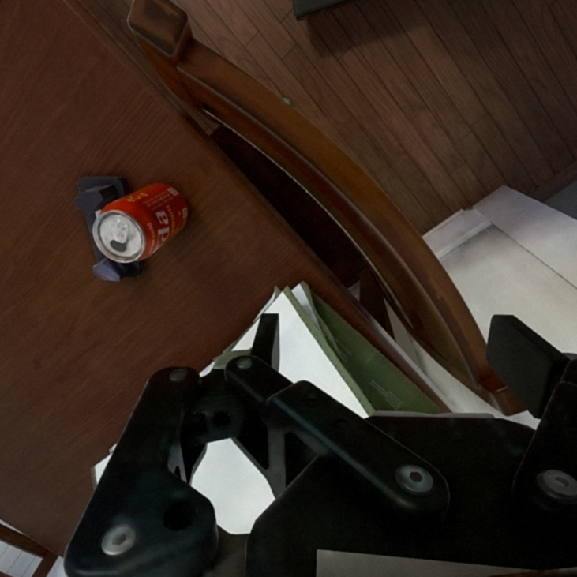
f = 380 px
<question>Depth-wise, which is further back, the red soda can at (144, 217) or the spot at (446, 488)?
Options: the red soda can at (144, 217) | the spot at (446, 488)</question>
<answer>the red soda can at (144, 217)</answer>
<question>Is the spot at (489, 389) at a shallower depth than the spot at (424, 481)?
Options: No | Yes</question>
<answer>No</answer>
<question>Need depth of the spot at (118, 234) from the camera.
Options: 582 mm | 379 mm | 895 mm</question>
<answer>379 mm</answer>
